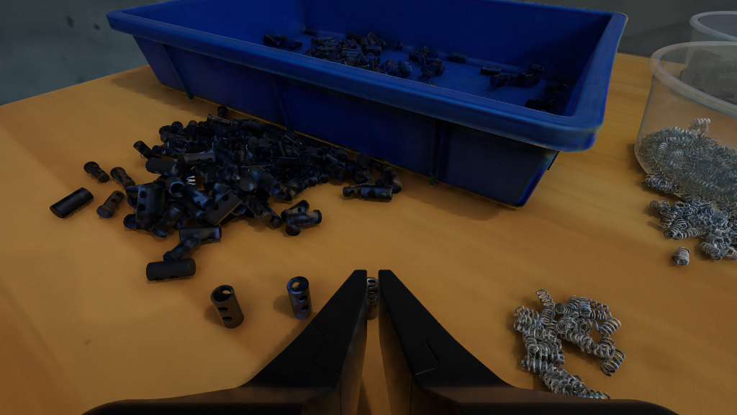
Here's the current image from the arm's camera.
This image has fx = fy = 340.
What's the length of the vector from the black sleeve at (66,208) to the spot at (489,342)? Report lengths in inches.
8.8 inches.
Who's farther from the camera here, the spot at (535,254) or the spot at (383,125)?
The spot at (383,125).
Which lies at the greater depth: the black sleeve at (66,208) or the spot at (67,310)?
The black sleeve at (66,208).
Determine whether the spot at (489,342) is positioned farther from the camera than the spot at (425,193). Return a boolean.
False
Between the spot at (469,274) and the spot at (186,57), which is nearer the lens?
The spot at (469,274).
